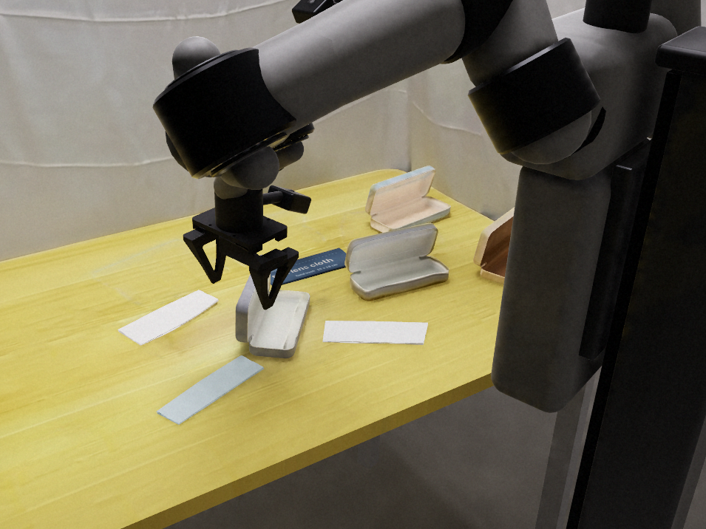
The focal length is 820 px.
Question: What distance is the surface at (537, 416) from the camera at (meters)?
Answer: 2.201 meters

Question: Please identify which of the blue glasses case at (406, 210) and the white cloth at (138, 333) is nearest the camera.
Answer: the white cloth

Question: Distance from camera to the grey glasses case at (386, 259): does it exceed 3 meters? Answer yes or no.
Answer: no

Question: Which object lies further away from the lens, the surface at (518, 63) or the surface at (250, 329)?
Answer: the surface at (250, 329)

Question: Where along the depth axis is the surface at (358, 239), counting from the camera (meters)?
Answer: 1.272 meters

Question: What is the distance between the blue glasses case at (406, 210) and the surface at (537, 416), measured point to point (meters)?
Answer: 0.915 meters

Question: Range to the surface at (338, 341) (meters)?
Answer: 1.166 meters

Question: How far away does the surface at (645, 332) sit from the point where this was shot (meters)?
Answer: 0.835 meters

